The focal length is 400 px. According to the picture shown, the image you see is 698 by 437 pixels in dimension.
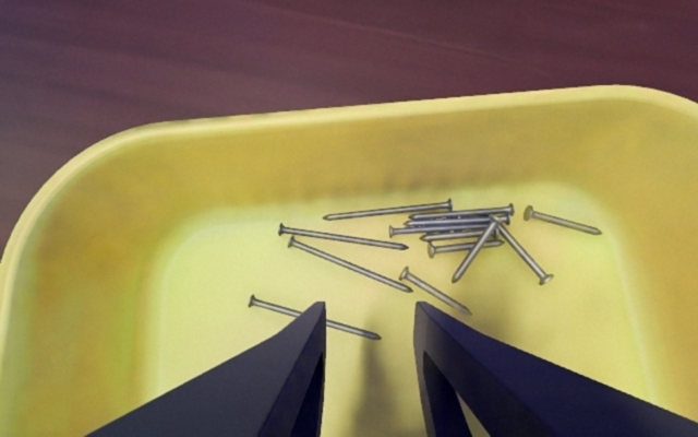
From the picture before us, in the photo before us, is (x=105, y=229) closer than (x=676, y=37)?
Yes

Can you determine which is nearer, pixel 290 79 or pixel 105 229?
pixel 105 229

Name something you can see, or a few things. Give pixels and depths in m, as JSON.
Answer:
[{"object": "medium nail", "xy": [482, 225], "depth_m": 0.185}, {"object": "long silver nail", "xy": [300, 233], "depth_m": 0.186}]

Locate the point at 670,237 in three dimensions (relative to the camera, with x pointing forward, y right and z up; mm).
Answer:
(160, 129, -8)

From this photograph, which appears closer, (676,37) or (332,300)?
(332,300)

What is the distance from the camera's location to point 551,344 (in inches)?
6.83

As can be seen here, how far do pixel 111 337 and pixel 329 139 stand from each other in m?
0.118

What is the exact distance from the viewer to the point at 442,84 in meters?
0.212

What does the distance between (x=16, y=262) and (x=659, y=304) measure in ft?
0.782

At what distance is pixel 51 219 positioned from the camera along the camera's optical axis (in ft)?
0.442

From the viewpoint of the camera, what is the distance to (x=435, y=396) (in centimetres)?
9.6

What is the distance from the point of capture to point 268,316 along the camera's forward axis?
181mm

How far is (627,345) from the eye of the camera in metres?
0.172

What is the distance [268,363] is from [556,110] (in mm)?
127

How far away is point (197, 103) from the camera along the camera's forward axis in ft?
0.703

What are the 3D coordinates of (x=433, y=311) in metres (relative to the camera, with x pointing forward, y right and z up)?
(0.098, 0.021, -0.023)

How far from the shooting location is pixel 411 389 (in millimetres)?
171

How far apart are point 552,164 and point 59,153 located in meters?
0.242
